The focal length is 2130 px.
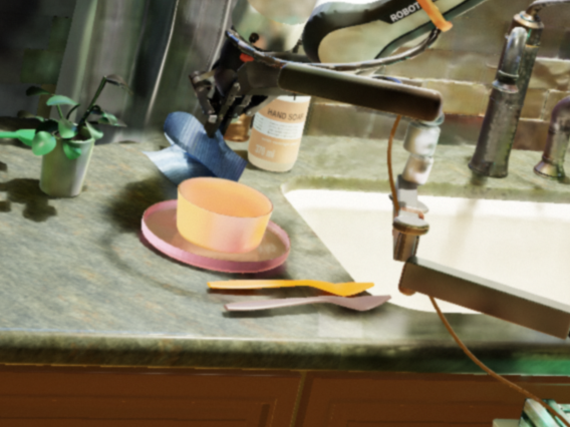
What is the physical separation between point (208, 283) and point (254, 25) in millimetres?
338

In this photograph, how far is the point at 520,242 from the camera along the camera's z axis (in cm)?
300.6

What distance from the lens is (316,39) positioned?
2.474 meters

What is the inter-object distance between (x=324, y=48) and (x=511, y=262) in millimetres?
657

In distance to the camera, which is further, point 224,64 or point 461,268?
point 461,268

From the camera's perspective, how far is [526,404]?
2500 millimetres

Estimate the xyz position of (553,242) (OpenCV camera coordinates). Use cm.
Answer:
(38.1, 4.1, 302.6)

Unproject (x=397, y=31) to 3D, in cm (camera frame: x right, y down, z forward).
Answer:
(13.0, -21.0, 245.9)

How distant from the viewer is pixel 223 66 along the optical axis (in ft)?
8.673

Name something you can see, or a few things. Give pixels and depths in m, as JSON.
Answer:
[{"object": "orange utensil", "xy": [350, 289], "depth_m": 2.518}, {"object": "orange bowl", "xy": [231, 207], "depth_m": 2.632}, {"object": "green leafy plant", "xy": [64, 174], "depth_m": 2.604}, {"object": "faucet", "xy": [497, 117], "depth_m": 2.978}]

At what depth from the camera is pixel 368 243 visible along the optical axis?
2916 millimetres

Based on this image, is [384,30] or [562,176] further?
[562,176]

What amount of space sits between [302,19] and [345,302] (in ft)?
1.175

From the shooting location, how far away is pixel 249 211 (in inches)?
103.24

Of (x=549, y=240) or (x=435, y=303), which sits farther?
(x=549, y=240)

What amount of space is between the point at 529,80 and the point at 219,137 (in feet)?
1.637

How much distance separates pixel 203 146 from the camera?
2.763 meters

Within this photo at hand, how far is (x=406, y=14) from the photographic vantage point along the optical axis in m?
2.444
